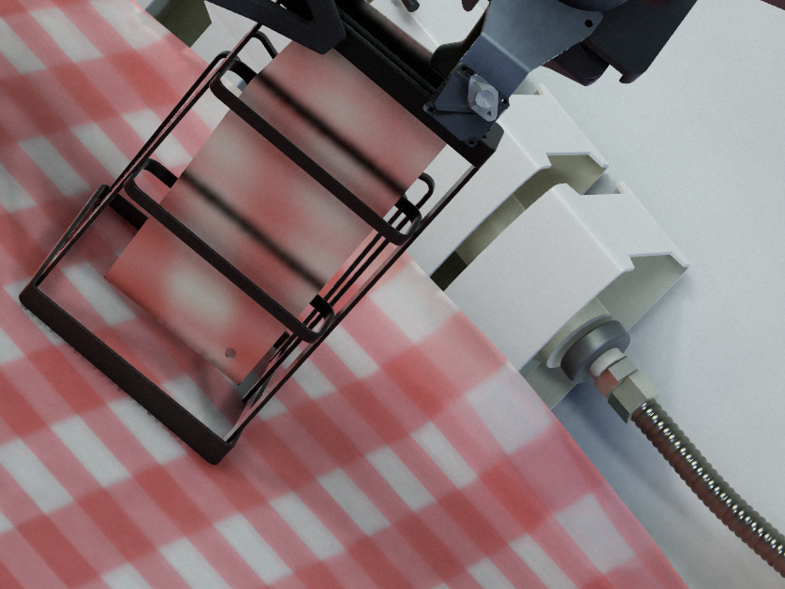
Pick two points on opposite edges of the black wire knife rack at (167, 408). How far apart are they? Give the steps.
True span ≈ 12.1 cm
Opposite edges: (159, 125), (359, 301)
Span in pixels = √((359 − 159)² + (301 − 125)²) = 266 px
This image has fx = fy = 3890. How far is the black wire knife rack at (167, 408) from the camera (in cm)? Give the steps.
Distance = focal length × true span ÷ span in pixels = 3890 × 12.1 ÷ 266 = 177.0 cm
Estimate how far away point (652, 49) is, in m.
1.602
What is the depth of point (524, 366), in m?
2.039
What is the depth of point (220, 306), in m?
1.780
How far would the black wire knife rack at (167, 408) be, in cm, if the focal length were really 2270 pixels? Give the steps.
Distance = focal length × true span ÷ span in pixels = 2270 × 12.1 ÷ 266 = 103.3 cm
